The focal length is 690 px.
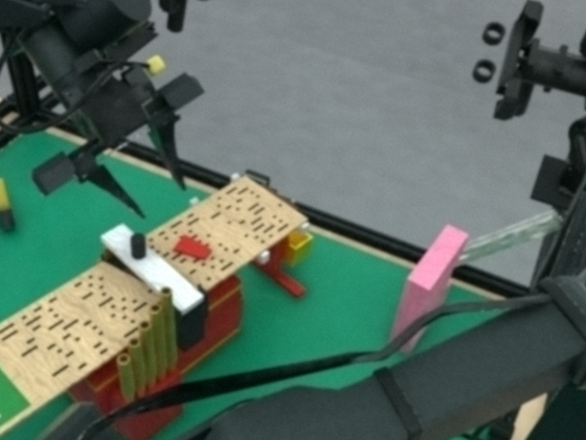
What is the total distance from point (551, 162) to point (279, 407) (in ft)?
3.092

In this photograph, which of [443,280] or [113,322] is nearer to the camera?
[113,322]

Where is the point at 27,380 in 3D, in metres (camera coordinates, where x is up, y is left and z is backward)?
(-0.154, 0.254, -0.654)

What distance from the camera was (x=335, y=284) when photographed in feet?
3.173

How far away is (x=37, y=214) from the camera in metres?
1.019

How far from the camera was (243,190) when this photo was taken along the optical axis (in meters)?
0.876

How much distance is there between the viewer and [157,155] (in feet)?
3.660

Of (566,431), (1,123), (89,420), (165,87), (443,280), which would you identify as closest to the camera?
(89,420)

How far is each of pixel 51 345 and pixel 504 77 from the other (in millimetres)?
734

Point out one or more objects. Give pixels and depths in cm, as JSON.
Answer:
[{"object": "polka board", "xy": [62, 354], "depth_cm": 67.9}]

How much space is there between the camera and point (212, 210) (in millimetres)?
845

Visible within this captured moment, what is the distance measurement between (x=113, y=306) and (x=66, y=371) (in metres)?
0.088

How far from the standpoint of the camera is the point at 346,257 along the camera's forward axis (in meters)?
1.007

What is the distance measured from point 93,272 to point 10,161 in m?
0.441

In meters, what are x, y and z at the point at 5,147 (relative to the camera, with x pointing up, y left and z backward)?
(0.121, 0.478, -1.133)

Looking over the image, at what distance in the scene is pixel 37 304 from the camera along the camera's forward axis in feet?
2.361

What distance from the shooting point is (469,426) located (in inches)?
14.69

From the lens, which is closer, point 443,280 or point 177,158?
point 177,158
